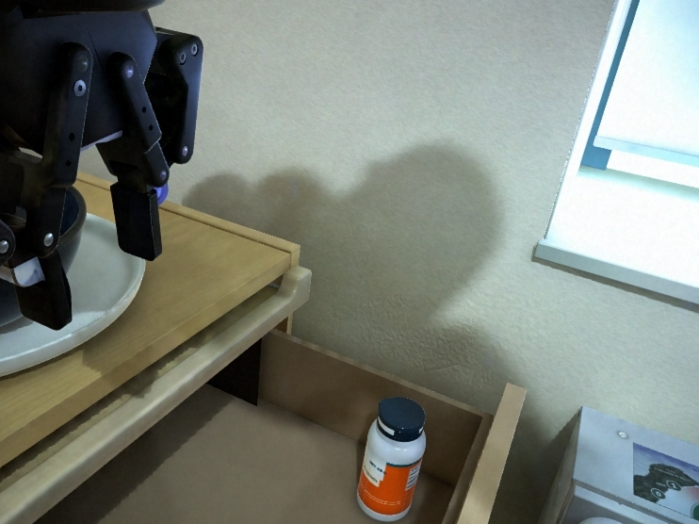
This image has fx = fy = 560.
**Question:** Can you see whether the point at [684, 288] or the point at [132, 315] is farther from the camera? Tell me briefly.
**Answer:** The point at [684, 288] is farther.

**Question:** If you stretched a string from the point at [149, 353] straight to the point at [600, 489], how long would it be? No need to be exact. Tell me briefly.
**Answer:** Approximately 0.40 meters.

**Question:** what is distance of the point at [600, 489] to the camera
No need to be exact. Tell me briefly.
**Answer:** I'd say 0.49 meters.

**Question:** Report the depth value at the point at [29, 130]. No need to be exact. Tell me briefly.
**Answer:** Maybe 0.19 meters.

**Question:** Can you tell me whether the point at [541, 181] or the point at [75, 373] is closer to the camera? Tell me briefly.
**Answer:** Closer: the point at [75, 373]

